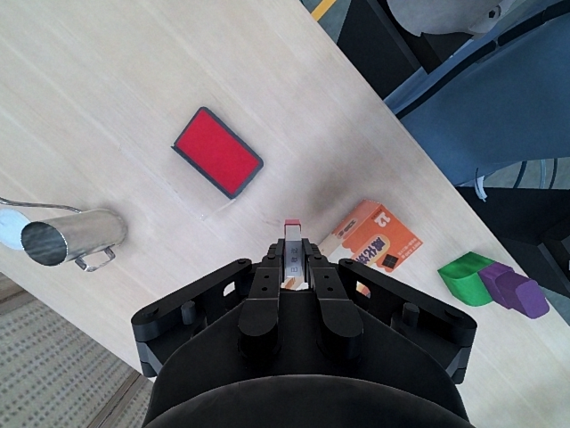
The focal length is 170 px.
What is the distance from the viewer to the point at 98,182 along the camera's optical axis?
284 mm

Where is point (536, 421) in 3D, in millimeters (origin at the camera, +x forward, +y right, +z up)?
(356, 539, -443)

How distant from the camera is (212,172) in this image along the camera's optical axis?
265 millimetres

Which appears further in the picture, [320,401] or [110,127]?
[110,127]

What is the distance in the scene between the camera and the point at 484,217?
38.8 cm

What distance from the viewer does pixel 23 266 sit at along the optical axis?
12.54 inches

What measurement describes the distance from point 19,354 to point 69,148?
681 mm

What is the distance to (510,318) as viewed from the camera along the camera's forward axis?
0.311 meters

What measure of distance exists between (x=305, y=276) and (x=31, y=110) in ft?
1.607

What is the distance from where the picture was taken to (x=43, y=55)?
0.249 m

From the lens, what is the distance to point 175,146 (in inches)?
10.26

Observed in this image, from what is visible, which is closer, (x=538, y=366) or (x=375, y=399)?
(x=375, y=399)

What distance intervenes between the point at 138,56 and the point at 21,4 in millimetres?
173

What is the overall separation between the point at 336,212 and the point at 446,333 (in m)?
0.229

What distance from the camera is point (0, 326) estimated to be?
466 millimetres

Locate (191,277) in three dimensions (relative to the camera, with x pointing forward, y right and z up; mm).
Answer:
(313, -177, -120)

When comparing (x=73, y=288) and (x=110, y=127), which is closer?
(x=110, y=127)
